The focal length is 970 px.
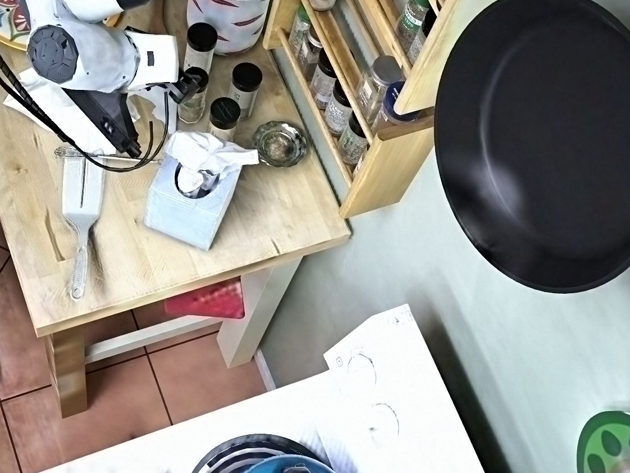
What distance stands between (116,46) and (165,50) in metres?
0.075

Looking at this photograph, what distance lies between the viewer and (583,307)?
1.085 metres

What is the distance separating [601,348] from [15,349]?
1.669 metres

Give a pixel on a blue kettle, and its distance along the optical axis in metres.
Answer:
(307, 469), 1.278 metres

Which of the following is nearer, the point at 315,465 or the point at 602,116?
the point at 602,116

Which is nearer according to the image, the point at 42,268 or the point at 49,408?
the point at 42,268

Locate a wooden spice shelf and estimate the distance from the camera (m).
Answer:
(385, 185), 1.366 m

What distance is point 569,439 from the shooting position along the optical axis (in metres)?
1.189

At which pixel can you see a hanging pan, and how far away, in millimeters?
(555, 62), 879 millimeters

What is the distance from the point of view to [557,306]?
1.133 metres

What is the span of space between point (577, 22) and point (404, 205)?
2.020 feet

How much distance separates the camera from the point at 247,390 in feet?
8.021

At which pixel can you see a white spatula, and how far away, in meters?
[80, 215], 1.543 meters

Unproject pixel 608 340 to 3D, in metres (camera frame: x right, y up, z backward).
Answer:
(0.321, -0.114, -1.056)

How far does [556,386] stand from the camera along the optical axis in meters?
1.185

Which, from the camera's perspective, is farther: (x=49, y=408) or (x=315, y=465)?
(x=49, y=408)

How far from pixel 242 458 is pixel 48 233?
463 millimetres

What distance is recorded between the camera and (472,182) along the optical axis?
0.967m

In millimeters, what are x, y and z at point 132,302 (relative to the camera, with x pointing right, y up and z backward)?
(-286, -103, -1523)

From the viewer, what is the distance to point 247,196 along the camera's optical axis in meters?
1.627

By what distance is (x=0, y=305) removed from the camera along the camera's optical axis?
7.887ft

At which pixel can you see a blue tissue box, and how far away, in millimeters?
(197,214), 1472 millimeters
